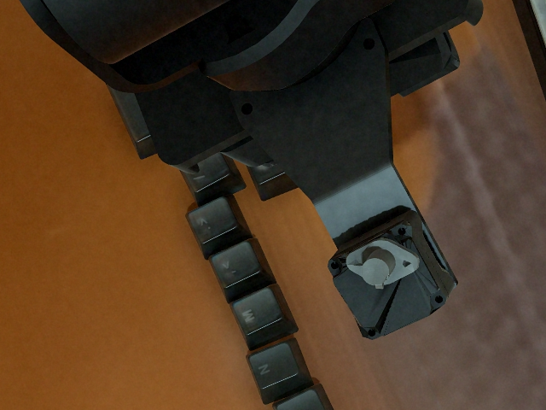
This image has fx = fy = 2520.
### distance from the spot at pixel (283, 178) to the small black keycap at pixel (273, 384)? Give it in cm.
Straight line: 7.3 cm.

### Roughly how far is the spot at pixel (368, 8) from the spot at pixel (180, 66) in the actual scene? Give it in cm.
Roughly 5.3 cm in a straight line.

### How far away does the spot at pixel (283, 178) sit from the point where this was shot? Give it in cm.
About 86.0 cm.

### How much farther into the scene does the small black keycap at pixel (273, 384) lie than the spot at pixel (394, 230)? Give it in cm.
Something like 15.7 cm.

### Camera distance of the spot at pixel (180, 66)? Give it in cm.
Looks like 67.0 cm.

### At what distance from the camera does the spot at pixel (194, 136) appear? Give it in cm.
Roughly 72.1 cm from the viewpoint.

### Range to the spot at pixel (368, 8)? Give it in cm.
Maybe 67.8 cm.

